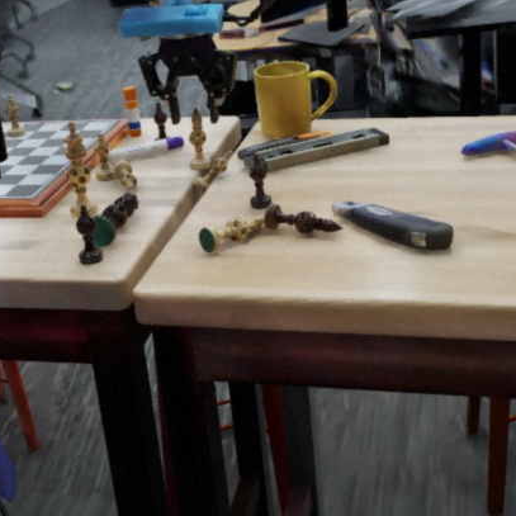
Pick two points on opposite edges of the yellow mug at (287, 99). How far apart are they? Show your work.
True size ~ 12.2 cm
Opposite edges: (257, 103), (336, 93)
Apparent size = sqrt((336 - 257)**2 + (103 - 93)**2) = 80 px
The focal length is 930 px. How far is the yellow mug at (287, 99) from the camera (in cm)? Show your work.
Depth = focal length * true size / apparent size = 930 * 12.2 / 80 = 141.8 cm
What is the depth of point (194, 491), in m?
1.082
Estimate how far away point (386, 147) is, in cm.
134.0
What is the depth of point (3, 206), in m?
1.229
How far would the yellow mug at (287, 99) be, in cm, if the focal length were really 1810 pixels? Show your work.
Depth = focal length * true size / apparent size = 1810 * 12.2 / 80 = 276.0 cm
